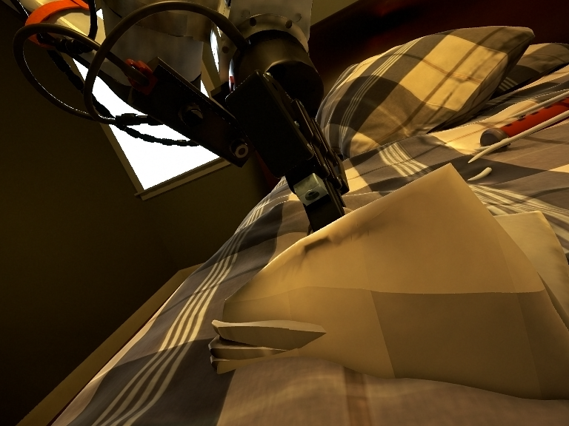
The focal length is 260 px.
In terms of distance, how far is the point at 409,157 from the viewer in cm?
52.1

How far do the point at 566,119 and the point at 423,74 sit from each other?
29.8 centimetres

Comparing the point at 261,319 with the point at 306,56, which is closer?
the point at 261,319

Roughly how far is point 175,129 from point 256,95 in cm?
13.2

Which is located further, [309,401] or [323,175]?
[323,175]

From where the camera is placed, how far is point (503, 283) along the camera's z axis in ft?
0.300

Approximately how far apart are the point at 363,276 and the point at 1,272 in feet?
5.824

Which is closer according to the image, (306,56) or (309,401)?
(309,401)

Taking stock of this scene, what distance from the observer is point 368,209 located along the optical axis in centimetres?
12.8

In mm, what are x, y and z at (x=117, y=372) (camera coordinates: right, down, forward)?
(-150, 143, 236)

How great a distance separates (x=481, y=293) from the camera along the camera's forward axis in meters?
0.096

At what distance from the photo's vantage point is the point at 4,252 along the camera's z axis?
1267 millimetres

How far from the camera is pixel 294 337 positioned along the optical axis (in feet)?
0.483

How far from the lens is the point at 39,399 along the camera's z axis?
3.997ft

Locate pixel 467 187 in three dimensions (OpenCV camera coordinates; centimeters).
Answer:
(7.0, -1.0, 10.1)

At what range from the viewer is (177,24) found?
0.795 feet

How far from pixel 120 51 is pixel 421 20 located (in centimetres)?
139.4
